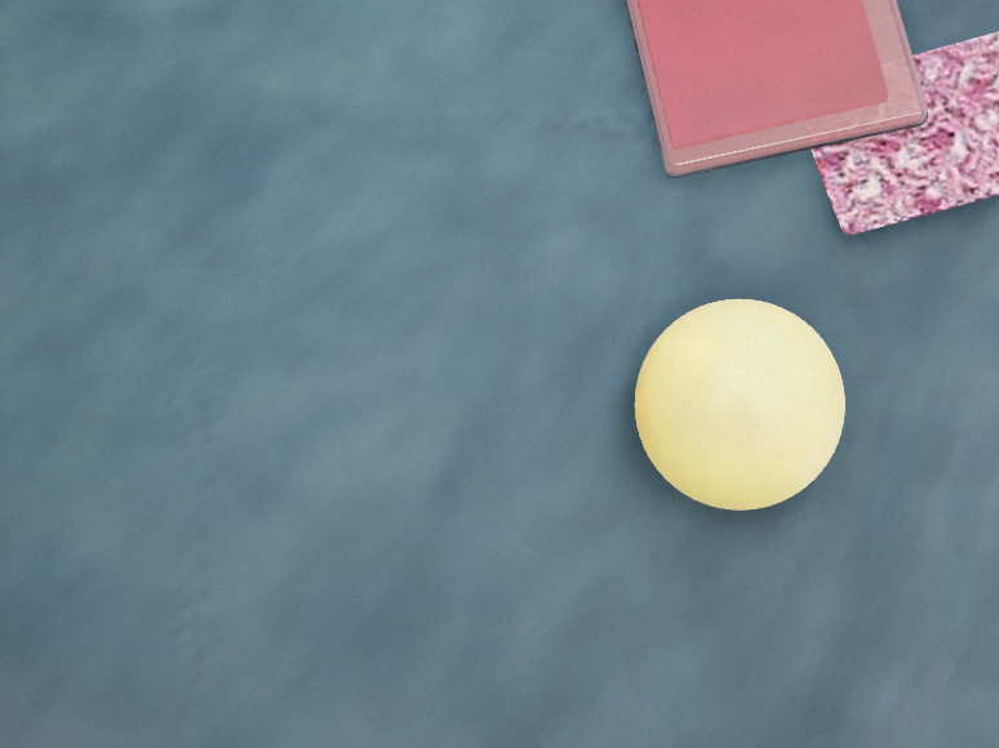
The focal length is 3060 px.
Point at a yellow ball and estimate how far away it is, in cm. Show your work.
Pixel: (778, 384)
Opposite edges: (665, 330), (814, 478)
Size in the image = √((814 - 665)² + (478 - 330)²) = 210 px
True size ≈ 6.1 cm
Distance = focal length · true size / size in the image = 3060 · 6.1 / 210 = 88.9 cm
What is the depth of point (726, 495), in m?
0.89
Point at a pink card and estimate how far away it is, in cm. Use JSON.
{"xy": [964, 141], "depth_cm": 97.3}
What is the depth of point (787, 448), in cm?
88.3
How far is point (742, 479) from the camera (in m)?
0.89
